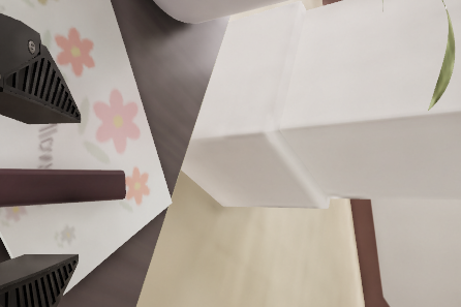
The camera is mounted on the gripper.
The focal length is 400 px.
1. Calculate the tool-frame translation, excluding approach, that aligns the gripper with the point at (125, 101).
Right by 0.6 centimeters and up by 6.5 centimeters
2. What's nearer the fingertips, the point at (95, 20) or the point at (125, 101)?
The point at (125, 101)
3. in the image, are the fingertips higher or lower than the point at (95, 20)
Lower
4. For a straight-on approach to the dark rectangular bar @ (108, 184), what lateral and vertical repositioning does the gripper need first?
Right by 0.5 centimeters and up by 0.2 centimeters
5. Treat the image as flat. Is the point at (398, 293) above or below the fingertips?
Below
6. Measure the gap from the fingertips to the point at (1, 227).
About 4.9 centimeters
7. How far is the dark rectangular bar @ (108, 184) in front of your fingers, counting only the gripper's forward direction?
About 6.4 centimeters
